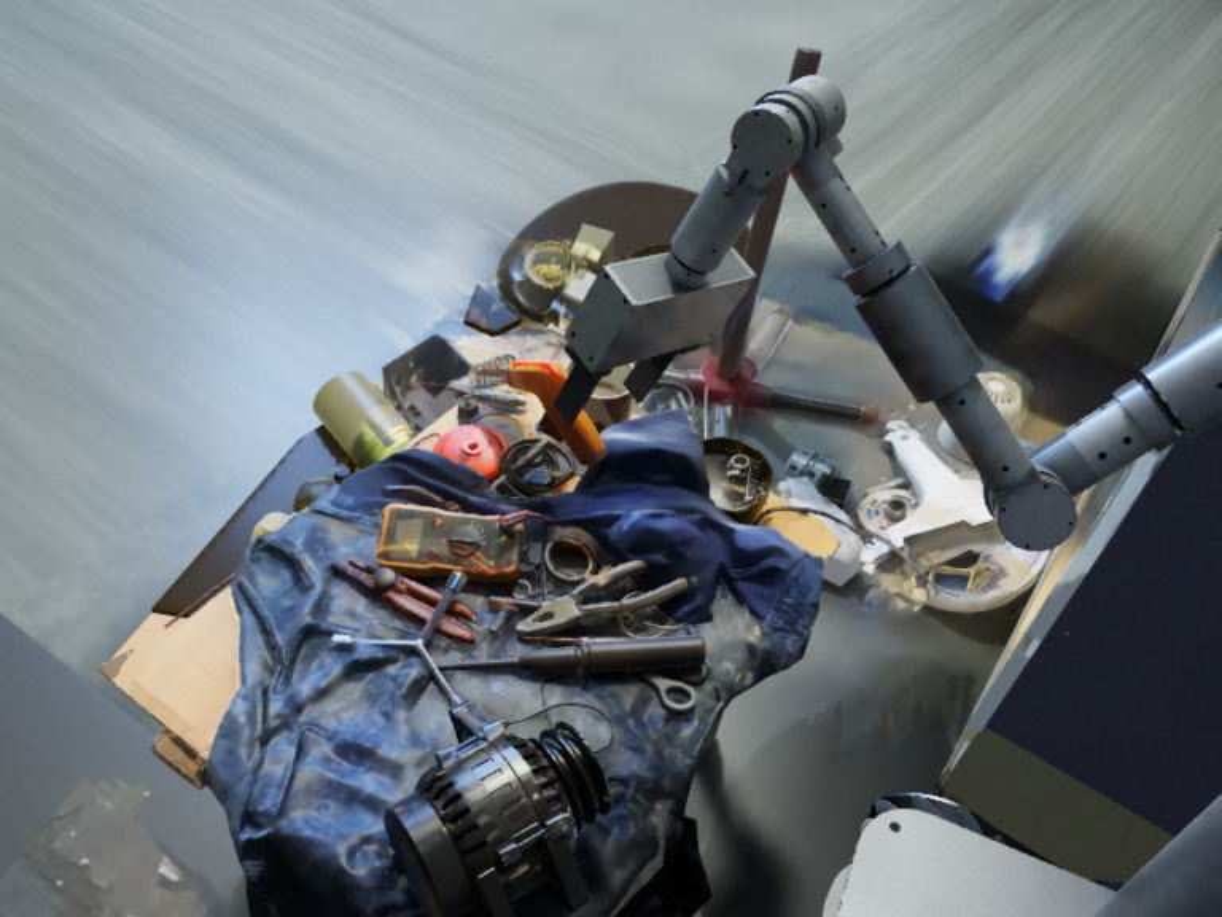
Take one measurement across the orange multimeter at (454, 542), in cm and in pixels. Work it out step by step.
Actual size ≈ 15.7 cm
Edge pixels: (378, 538), (523, 547)
Apparent size = √((523 − 378)² + (547 − 538)²) = 145 px
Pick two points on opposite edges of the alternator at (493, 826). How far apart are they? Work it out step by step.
Actual size ≈ 14.5 cm
Edge pixels: (476, 910), (513, 733)
Apparent size = √((513 − 476)² + (910 − 733)²) = 181 px
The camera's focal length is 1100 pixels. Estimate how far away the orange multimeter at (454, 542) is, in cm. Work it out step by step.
Distance = focal length × actual size ÷ apparent size = 1100 × 15.7 ÷ 145 = 119.1 cm
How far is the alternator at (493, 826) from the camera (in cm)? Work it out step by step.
Distance = focal length × actual size ÷ apparent size = 1100 × 14.5 ÷ 181 = 88.1 cm
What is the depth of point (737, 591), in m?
1.213
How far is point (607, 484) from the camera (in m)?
1.244
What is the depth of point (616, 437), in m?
1.254
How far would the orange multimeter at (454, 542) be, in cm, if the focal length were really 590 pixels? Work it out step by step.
Distance = focal length × actual size ÷ apparent size = 590 × 15.7 ÷ 145 = 63.9 cm
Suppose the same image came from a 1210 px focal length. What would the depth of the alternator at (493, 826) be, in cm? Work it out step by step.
Distance = focal length × actual size ÷ apparent size = 1210 × 14.5 ÷ 181 = 96.9 cm
